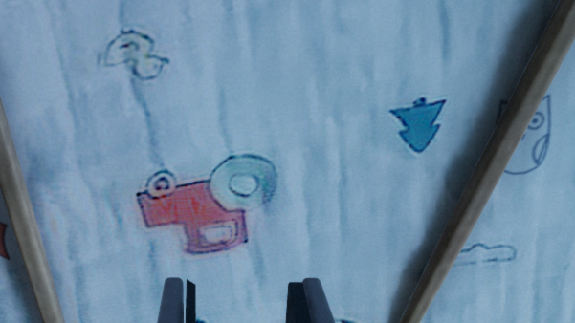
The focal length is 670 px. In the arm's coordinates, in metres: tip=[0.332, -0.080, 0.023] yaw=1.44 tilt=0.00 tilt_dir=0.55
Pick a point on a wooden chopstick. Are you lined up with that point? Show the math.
Wooden chopstick: at (511, 125)
Going straight down, the gripper lands at: (229, 171)
Gap right in the picture ≈ 0.082 m
Gap up in the picture ≈ 0.019 m
Picture right, in the arm's axes = (cos(yaw), sin(yaw)) = (cos(1.44), sin(1.44)) = (0.130, 0.991)
Picture up, in the arm's axes = (-sin(yaw), cos(yaw)) = (-0.991, 0.130)
Move = gap right × picture right + gap up × picture up = 0.082 × (0.130, 0.991) + 0.019 × (-0.991, 0.130) = (-0.008, 0.084) m
Goal = tip + move = (0.332, -0.080) + (-0.008, 0.084) = (0.324, 0.004) m
Length of the move = √((-0.008)² + 0.084²) = 0.084 m
Lined up (within 0.02 m)? 0.084 ≥ 0.02, so no
